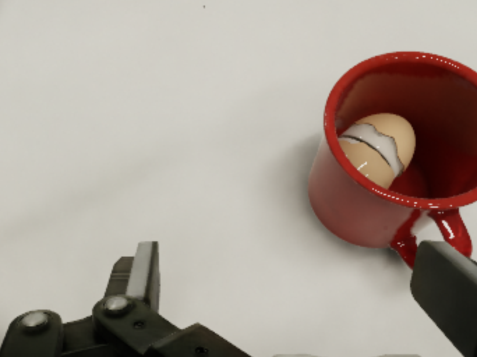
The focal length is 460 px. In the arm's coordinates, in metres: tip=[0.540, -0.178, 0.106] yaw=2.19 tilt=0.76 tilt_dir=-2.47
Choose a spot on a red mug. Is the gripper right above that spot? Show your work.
Red mug: at (474, 127)
Going straight down, the gripper lands at: (253, 311)
Gap right in the picture: about 0.117 m
Gap up in the picture: about 0.087 m
Picture right, in the arm's axes = (cos(yaw), sin(yaw)) = (cos(2.19), sin(2.19)) = (-0.580, 0.814)
Picture up, in the arm's axes = (-sin(yaw), cos(yaw)) = (-0.814, -0.580)
Move = gap right * picture right + gap up * picture up = 0.117 * (-0.580, 0.814) + 0.087 * (-0.814, -0.580) = (-0.139, 0.045) m
Goal = tip + move = (0.540, -0.178) + (-0.139, 0.045) = (0.401, -0.133) m
Distance to move = sqrt((-0.139)^2 + 0.045^2) = 0.146 m
Lined up (within 0.02 m)? 0.146 >= 0.02, so no
